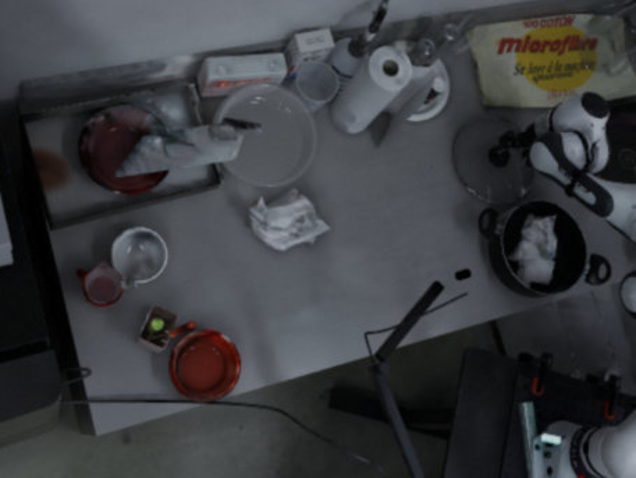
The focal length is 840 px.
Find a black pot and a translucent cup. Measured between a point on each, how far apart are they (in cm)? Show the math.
Black pot: pixel (568, 258), depth: about 223.2 cm
Translucent cup: pixel (316, 82), depth: about 218.6 cm
Difference across the image: about 81.1 cm
Depth difference = 223.2 - 218.6 = 4.6 cm
Distance = sqrt(difference across the image^2 + depth difference^2) = sqrt(81.1^2 + 4.6^2) = 81.2 cm
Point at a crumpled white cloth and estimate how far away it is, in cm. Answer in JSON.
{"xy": [533, 251], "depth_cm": 219.1}
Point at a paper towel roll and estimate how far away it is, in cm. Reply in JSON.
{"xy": [375, 81], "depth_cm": 192.6}
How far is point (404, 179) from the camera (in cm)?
219.9
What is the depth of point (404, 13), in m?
2.151
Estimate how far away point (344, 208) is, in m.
2.134
